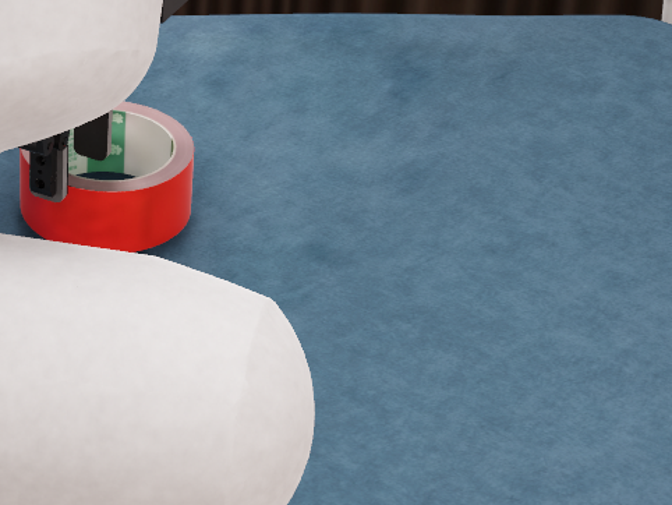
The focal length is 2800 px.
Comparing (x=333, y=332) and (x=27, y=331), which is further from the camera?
(x=333, y=332)

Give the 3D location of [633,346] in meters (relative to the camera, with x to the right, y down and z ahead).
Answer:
(0.175, 0.055, 1.644)

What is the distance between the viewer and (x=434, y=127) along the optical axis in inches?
72.16

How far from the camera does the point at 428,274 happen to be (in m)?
1.691

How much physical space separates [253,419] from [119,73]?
0.128 metres

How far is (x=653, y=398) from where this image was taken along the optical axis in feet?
5.259

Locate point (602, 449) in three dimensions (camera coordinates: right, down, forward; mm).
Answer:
(148, 110, 1560)

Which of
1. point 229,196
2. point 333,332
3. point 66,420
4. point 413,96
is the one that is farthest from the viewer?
point 413,96

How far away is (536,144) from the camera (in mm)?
1825

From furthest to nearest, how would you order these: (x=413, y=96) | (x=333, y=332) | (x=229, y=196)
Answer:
(x=413, y=96), (x=229, y=196), (x=333, y=332)

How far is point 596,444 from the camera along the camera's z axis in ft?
5.129

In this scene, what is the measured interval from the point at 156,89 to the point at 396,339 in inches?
12.10

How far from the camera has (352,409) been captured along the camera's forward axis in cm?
157.4

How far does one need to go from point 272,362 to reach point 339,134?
86.5 cm

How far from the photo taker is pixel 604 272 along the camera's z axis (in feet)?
5.598

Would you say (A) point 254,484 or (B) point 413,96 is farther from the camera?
(B) point 413,96

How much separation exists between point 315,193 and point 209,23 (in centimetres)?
22.1

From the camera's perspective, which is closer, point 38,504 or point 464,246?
point 38,504

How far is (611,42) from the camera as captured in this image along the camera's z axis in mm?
1944

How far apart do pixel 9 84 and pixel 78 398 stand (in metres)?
0.108

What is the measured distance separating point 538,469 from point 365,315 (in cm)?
16.6

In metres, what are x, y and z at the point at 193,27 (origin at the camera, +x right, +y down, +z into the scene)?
(-0.098, -0.154, 1.920)

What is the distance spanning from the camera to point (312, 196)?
1.754 metres
